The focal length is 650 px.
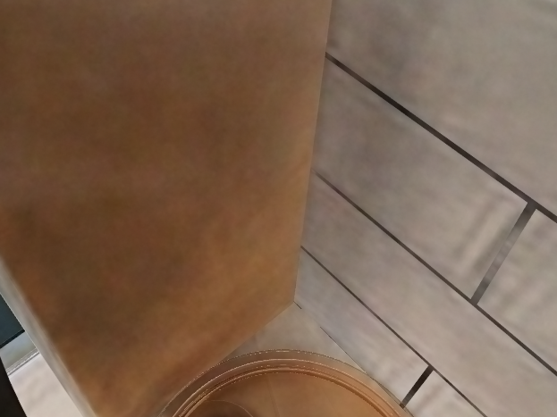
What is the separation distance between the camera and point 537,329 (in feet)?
0.425

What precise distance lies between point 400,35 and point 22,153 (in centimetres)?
6.4

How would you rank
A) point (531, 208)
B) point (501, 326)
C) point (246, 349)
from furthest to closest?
point (246, 349)
point (501, 326)
point (531, 208)

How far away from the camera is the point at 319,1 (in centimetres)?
11.4

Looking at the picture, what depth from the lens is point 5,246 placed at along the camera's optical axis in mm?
101

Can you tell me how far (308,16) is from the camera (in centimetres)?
11.4

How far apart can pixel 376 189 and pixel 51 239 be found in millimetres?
70

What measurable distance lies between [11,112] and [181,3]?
2.8cm

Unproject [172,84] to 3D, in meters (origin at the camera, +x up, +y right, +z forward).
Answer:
(0.020, -0.017, 0.101)

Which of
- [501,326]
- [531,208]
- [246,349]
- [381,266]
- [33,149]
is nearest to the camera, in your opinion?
[33,149]

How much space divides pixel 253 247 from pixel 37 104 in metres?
0.088

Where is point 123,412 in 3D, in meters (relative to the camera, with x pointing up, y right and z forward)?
(-0.056, -0.043, 0.180)

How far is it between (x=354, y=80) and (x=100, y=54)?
56 millimetres

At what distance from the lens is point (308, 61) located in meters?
0.124

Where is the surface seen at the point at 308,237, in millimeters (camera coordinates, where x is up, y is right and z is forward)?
(-8, 8, 183)

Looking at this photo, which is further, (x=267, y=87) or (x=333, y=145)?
(x=333, y=145)

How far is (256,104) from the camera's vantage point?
0.122 metres

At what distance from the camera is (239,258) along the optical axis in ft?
0.538

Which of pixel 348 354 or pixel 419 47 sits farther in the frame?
pixel 348 354

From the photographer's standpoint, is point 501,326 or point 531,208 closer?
point 531,208

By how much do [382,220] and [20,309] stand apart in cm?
7.9

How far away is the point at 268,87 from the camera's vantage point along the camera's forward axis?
0.121 metres

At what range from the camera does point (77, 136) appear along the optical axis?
3.73 inches
